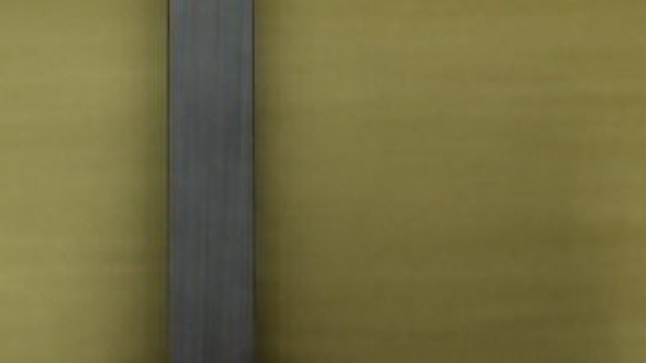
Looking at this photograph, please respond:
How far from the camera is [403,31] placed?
164mm

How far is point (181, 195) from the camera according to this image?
152mm

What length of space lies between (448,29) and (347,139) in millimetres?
18

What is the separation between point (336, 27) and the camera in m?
0.163

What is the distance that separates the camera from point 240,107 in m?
0.154

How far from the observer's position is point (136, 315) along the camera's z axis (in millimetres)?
157

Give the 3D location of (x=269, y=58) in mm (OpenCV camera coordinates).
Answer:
(-6, -15, 162)

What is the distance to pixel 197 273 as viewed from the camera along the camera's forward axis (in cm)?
15.2

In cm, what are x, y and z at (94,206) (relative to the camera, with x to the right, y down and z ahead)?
(-2.7, 0.3, 15.9)

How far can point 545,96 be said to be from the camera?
164 mm

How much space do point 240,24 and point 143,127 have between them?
0.017 m

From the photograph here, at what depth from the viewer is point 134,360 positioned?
15.7cm

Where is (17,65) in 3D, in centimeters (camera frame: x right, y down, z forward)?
(-3.6, -1.4, 16.0)

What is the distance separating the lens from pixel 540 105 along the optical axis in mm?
164
